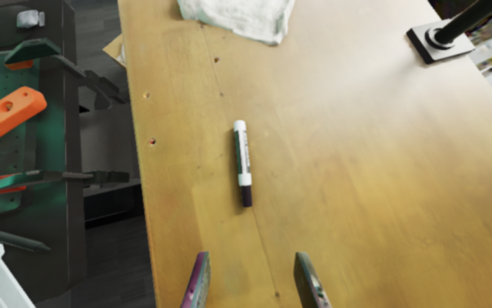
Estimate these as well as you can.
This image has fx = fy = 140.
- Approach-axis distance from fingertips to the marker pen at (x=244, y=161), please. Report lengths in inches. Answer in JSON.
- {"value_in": 4.5}
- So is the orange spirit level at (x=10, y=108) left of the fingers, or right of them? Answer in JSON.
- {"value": "left"}
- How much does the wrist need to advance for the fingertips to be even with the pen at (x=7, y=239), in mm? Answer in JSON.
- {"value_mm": 91}
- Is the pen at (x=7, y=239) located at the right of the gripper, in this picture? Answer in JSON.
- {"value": false}
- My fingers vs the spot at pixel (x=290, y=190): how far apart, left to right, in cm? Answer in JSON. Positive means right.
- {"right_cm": 6.0}
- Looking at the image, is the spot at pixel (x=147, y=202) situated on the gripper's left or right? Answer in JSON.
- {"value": "left"}
